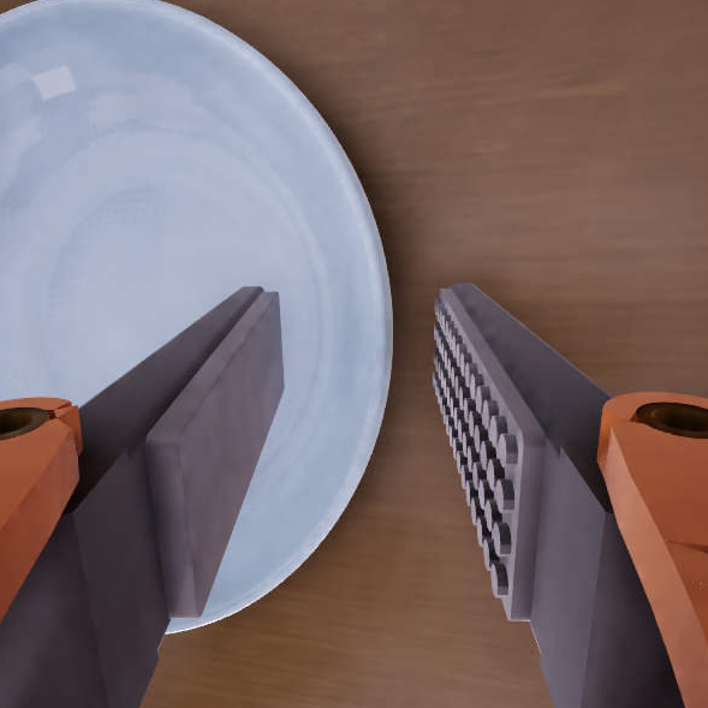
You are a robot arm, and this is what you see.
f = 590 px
depth of point column 689, row 213
Use cm. 11.9 centimeters.
What is the distance between the camera and point column 608, row 11 (cm)? 12.0 centimeters.
Let me know the depth of point column 692, row 179. Use cm. 11.9 centimeters.
